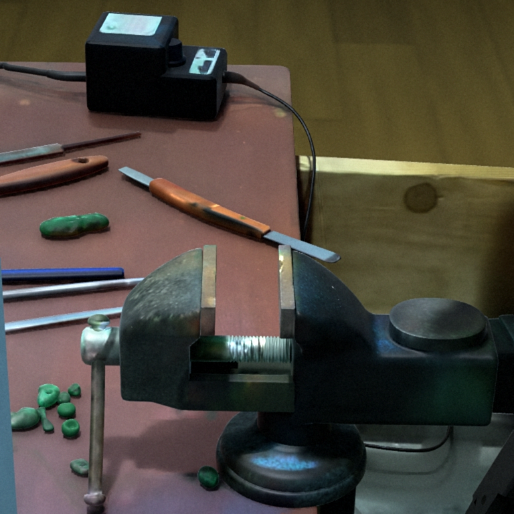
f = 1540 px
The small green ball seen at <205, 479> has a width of 11 millimeters.
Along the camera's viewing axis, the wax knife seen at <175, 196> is 1012 millimeters out.
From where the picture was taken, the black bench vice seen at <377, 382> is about 734 millimeters away.
